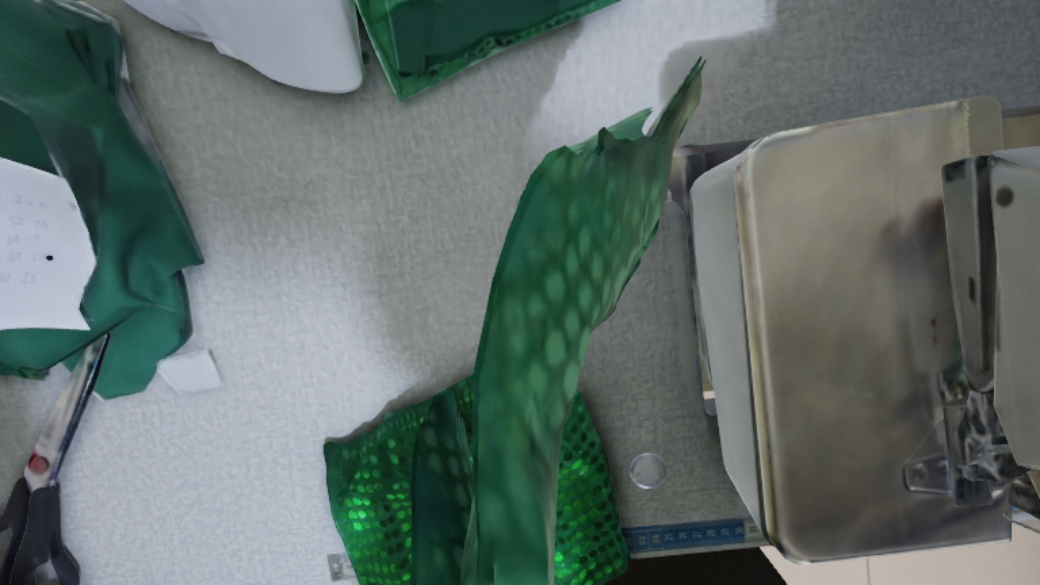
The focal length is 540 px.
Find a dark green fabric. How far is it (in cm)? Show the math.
Pixel: (137, 345)
Endpoints: (96, 396), (188, 293)
Apparent size = sqrt((188 - 96)^2 + (396 - 293)^2) = 138 px
True size ≈ 10.1 cm
Distance from the camera = focal length * true size / apparent size = 540 * 10.1 / 138 = 39.5 cm
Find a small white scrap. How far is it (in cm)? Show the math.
Pixel: (202, 377)
Endpoints: (164, 378), (215, 367)
Apparent size = sqrt((215 - 164)^2 + (378 - 367)^2) = 52 px
True size ≈ 3.9 cm
Distance from the camera = focal length * true size / apparent size = 540 * 3.9 / 52 = 40.5 cm
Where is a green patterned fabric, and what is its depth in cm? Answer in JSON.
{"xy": [595, 214], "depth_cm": 10.7}
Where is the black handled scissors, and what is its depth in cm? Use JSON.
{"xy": [35, 508], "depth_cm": 38.3}
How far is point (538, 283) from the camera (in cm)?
9.4
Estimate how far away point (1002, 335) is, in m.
0.214
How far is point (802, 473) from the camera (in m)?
0.271
